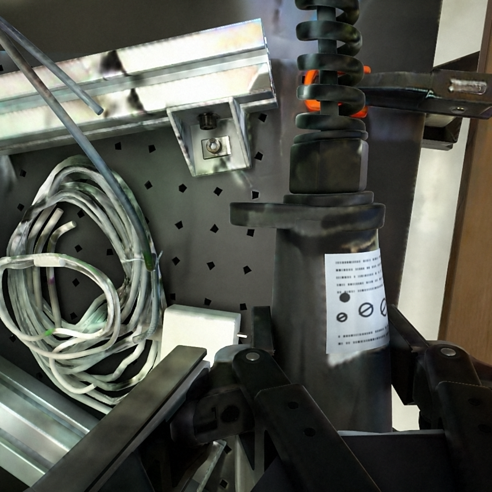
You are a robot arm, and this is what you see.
| the coiled grey cable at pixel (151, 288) left or right of hand | left |
| the coiled grey cable forward offset from the gripper tips along the gripper's axis (centimeters) | 10.7 |
